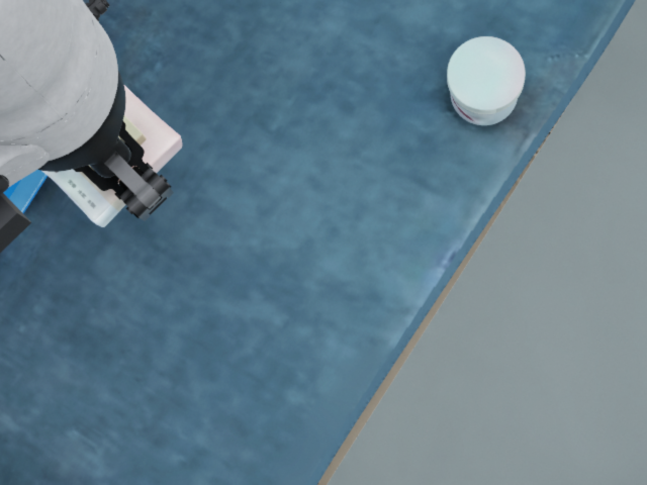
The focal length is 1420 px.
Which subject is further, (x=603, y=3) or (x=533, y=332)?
(x=533, y=332)

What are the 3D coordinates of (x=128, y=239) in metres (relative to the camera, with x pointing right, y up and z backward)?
(-0.140, 0.002, -1.023)

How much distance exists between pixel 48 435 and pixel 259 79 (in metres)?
0.297

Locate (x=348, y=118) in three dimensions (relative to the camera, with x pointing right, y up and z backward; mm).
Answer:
(18, 89, -1027)

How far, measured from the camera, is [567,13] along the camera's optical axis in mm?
1030

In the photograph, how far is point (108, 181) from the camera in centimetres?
82.0

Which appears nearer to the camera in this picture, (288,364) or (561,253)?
(288,364)

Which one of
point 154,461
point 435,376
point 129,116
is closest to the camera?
point 129,116

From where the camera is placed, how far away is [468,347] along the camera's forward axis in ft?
5.676

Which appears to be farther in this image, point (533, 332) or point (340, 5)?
point (533, 332)

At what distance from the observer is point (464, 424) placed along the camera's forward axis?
1.712 meters

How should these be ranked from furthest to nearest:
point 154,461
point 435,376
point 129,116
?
1. point 435,376
2. point 154,461
3. point 129,116

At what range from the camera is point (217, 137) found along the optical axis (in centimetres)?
103.3

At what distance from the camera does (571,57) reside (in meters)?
1.023

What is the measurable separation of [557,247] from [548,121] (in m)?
0.746

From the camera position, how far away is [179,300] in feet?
3.317

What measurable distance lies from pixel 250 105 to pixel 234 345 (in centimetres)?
17.5

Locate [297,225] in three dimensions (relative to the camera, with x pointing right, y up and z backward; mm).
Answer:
(-18, 12, -1015)

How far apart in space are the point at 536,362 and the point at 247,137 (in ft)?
2.586

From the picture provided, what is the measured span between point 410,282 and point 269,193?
0.120 meters

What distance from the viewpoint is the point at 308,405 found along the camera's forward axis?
989 millimetres

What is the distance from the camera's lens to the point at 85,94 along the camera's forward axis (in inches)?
26.61

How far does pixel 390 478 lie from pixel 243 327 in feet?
2.462
